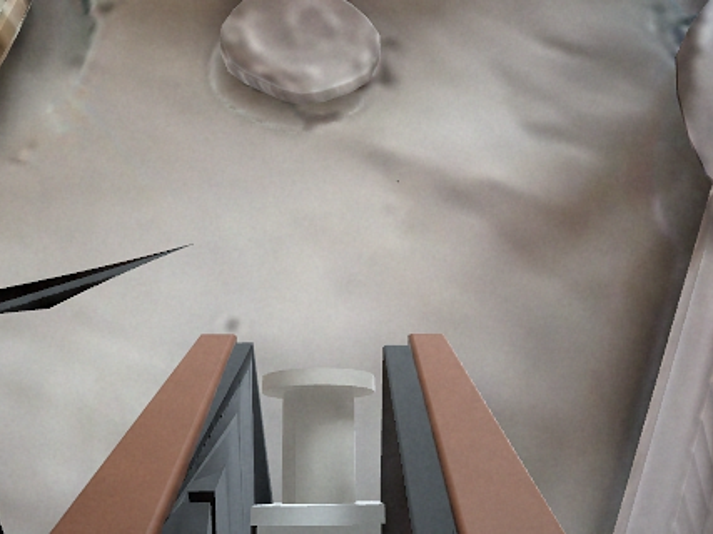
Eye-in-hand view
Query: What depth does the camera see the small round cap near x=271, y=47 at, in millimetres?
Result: Close to 139mm.
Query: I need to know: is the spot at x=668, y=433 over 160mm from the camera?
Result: no
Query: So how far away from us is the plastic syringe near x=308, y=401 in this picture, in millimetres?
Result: Maybe 81mm.
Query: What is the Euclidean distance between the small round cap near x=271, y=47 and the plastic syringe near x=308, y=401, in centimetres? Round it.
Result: Around 9cm, point to point.
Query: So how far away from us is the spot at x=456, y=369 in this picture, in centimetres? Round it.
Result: Around 7cm.
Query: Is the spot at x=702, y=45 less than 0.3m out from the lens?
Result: yes
